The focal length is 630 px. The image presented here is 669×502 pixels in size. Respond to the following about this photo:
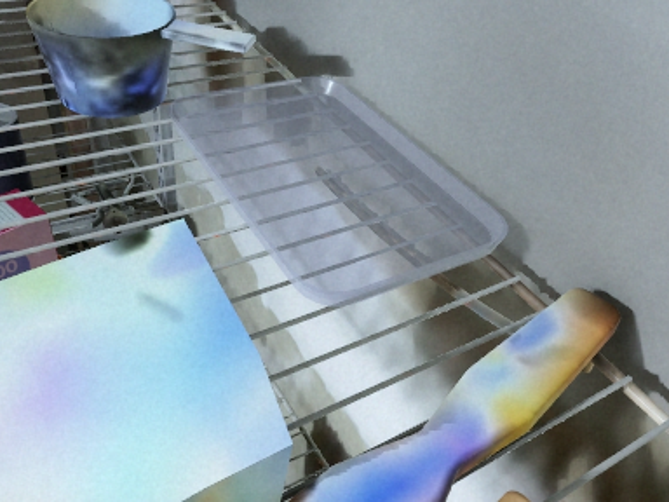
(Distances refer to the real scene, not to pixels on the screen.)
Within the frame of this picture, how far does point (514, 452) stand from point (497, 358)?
7.27 inches

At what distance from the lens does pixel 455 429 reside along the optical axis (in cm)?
24.2

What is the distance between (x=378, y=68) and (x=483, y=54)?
10.6cm

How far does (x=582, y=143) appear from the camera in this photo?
1.025ft

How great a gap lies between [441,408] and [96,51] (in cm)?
29.4

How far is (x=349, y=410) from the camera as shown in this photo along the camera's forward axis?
64.5 centimetres

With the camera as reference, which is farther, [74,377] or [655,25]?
[655,25]

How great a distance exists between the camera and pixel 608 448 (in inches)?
13.81

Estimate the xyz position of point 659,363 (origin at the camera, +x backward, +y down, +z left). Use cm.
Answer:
(-30.7, 5.5, -16.0)

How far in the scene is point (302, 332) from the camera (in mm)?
699

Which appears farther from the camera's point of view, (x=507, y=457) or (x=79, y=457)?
(x=507, y=457)

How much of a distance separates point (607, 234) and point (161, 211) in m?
0.82

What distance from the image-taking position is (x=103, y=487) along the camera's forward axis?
186 millimetres

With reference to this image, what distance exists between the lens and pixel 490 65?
35.2 cm

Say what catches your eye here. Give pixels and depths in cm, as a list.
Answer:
- clear plastic container [364, 227]: 35.5 cm

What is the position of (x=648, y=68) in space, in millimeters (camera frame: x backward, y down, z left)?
(-272, -80, -137)

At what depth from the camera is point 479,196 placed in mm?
388

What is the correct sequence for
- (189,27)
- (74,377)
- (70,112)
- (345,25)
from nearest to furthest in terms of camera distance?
1. (74,377)
2. (189,27)
3. (345,25)
4. (70,112)
